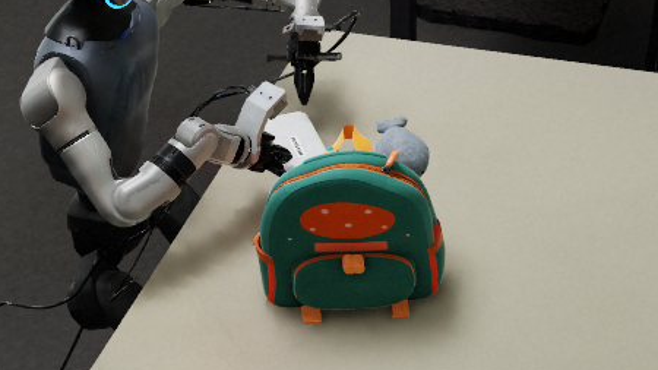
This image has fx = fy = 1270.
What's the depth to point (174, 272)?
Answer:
1.91 meters
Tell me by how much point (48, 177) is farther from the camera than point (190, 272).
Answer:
1.52 meters
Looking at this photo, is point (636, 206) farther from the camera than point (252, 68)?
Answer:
Nope
